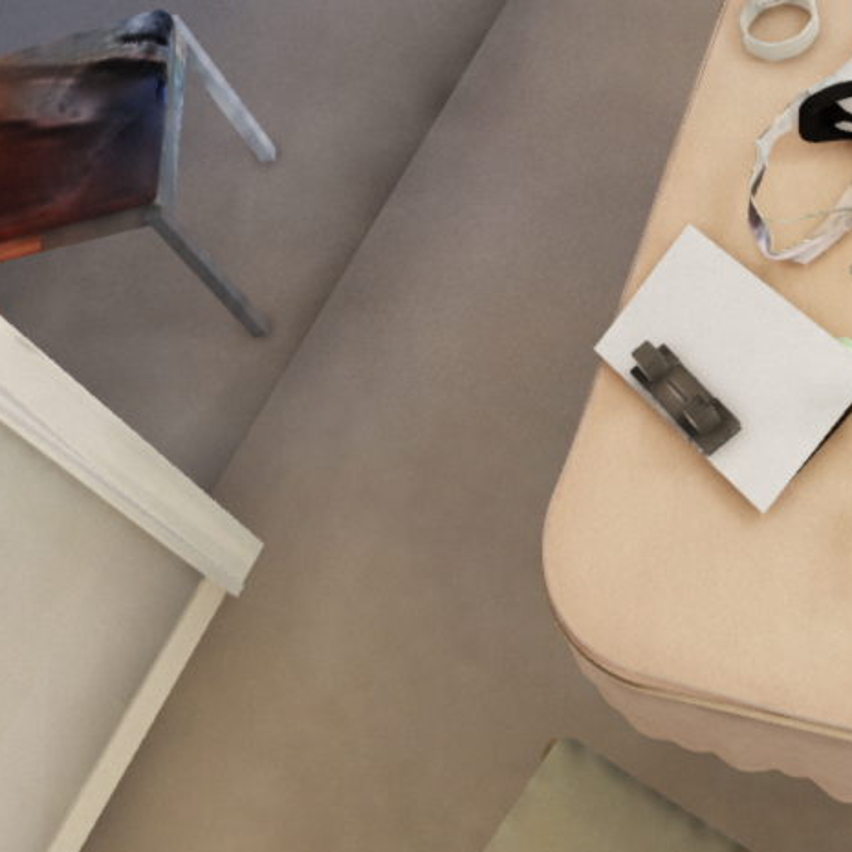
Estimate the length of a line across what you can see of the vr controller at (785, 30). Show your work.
Actual span ≈ 9.4 cm
Edges: (742, 30), (819, 30)
Apparent span = 819 − 742 = 77 px
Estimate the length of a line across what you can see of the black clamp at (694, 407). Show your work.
Actual span ≈ 14.0 cm
Edges: (636, 348), (726, 441)
Apparent span = √((726 − 636)² + (441 − 348)²) = 129 px
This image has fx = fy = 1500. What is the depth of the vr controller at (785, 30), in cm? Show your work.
Distance from the camera = focal length × actual span / apparent span = 1500 × 9.4 / 77 = 183.1 cm
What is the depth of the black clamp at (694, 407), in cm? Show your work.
Distance from the camera = focal length × actual span / apparent span = 1500 × 14.0 / 129 = 162.8 cm
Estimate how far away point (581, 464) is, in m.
1.641
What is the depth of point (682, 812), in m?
1.786
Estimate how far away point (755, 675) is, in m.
1.479
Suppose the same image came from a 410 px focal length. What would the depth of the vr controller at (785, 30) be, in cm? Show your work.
Distance from the camera = focal length × actual span / apparent span = 410 × 9.4 / 77 = 50.1 cm
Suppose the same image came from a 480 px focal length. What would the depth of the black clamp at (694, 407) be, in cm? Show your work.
Distance from the camera = focal length × actual span / apparent span = 480 × 14.0 / 129 = 52.1 cm
